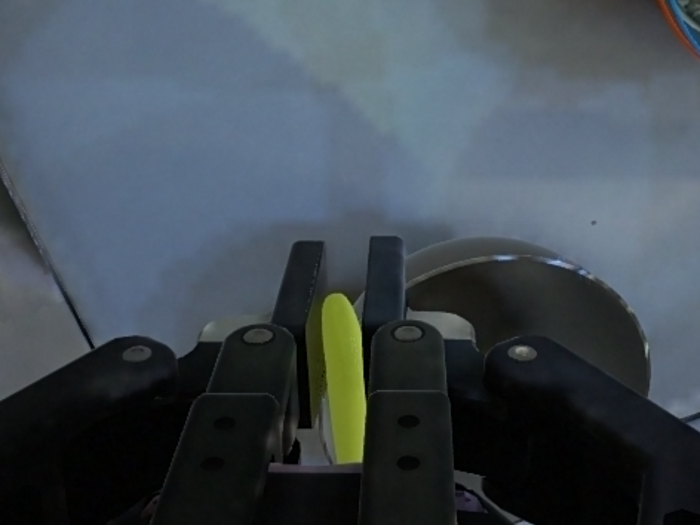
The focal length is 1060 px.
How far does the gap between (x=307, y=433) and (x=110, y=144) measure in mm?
152

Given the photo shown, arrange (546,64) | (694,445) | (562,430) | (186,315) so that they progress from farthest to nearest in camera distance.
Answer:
(186,315) → (546,64) → (562,430) → (694,445)

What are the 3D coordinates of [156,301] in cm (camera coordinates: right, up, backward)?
(-7.5, -1.5, -41.6)

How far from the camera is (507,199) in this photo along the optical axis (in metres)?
0.409

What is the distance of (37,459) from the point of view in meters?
0.154

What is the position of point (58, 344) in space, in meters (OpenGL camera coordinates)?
(-0.113, -0.032, -0.423)

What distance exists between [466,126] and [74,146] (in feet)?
0.466

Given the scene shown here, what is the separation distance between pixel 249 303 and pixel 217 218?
0.039 meters

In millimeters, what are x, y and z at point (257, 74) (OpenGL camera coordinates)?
(-33, 66, -373)

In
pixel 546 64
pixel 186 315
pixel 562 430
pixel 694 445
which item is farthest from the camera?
pixel 186 315

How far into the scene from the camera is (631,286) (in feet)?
1.442

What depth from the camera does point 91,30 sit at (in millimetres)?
361

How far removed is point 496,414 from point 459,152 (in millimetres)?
241

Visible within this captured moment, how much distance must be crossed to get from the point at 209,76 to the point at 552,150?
132mm

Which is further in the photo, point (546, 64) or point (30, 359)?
point (30, 359)

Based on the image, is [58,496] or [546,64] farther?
[546,64]

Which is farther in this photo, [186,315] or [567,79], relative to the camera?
[186,315]

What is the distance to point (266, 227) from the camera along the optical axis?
1.323ft

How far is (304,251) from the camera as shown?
0.208m

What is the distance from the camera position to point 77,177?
388 mm

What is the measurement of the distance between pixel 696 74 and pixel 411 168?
0.378ft

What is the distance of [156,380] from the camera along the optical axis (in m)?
0.166

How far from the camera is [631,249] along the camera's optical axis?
1.411ft
